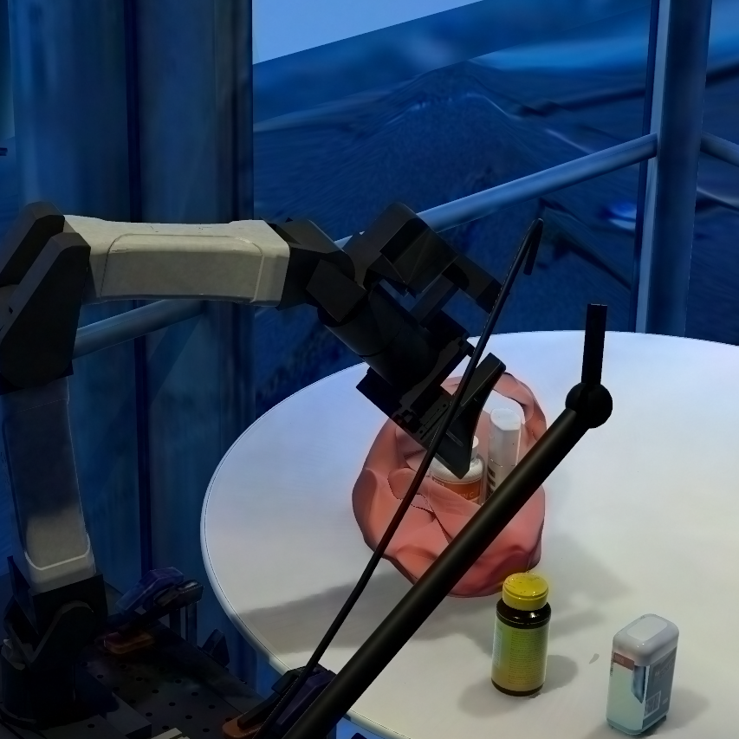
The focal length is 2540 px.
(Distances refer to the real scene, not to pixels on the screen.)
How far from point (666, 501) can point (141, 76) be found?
3.414 feet

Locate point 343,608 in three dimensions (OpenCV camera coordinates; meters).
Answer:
(-0.017, 0.159, 1.691)

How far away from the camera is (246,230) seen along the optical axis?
6.800 feet

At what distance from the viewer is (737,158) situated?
3.853m

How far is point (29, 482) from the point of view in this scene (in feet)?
6.755

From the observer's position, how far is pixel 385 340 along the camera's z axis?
2147mm

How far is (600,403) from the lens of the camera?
177.5 centimetres

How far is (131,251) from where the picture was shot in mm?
2004

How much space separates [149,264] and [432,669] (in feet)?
1.770

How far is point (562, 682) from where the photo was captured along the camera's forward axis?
2.336 meters

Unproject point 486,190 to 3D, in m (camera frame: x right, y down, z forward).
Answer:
(0.169, -0.260, 3.676)

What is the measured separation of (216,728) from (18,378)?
1.412ft

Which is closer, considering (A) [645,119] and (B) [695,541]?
(B) [695,541]

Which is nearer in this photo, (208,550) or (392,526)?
(392,526)

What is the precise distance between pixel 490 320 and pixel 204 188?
1605 millimetres

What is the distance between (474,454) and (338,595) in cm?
20.3

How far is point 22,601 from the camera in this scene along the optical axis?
214.3 cm

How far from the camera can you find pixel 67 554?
6.890 ft

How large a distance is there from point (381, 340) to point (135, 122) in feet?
4.178

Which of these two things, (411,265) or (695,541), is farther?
(695,541)

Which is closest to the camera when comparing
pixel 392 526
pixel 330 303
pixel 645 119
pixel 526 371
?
pixel 392 526

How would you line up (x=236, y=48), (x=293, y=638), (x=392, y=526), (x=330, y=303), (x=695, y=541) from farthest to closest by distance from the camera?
(x=236, y=48), (x=695, y=541), (x=293, y=638), (x=330, y=303), (x=392, y=526)

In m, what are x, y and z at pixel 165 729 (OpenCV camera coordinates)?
(-0.181, 0.319, 2.247)
